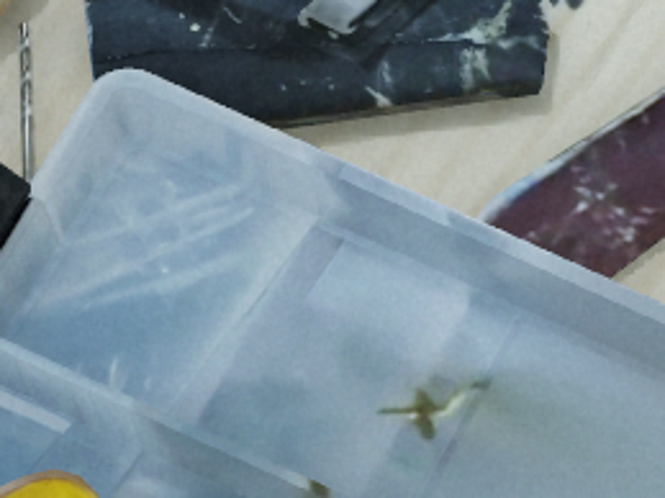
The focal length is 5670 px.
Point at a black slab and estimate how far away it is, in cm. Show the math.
Position in the image: (211, 47)
Opposite edges: (89, 67), (549, 40)
Size in the image = sqrt((549 - 89)**2 + (67 - 40)**2) = 461 px
True size ~ 12.0 cm
Distance = focal length * true size / size in the image = 5670 * 12.0 / 461 = 147.6 cm
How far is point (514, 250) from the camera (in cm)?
141.1
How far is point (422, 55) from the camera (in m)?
1.478
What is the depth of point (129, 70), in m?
1.427
